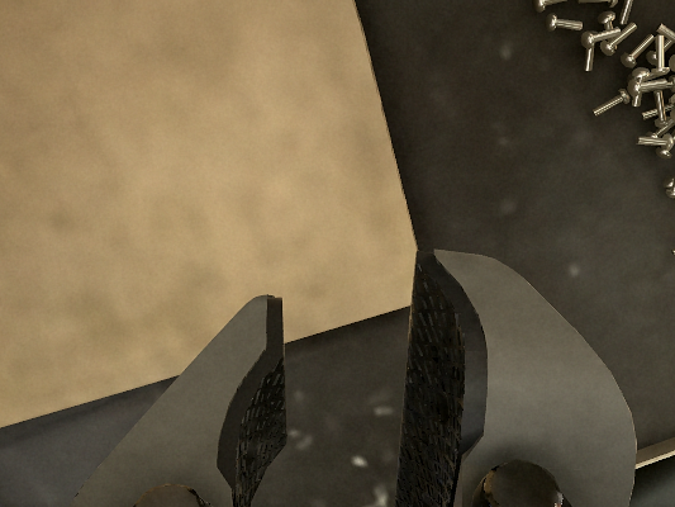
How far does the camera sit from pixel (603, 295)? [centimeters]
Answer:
approximately 25.2 centimeters
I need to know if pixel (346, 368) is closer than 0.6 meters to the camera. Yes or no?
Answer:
yes
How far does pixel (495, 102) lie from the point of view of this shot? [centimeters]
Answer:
approximately 22.5 centimeters
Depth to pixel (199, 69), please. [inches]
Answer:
approximately 7.9 inches
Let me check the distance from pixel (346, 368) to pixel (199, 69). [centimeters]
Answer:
approximately 10.6 centimeters
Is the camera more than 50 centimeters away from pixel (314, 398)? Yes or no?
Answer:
no
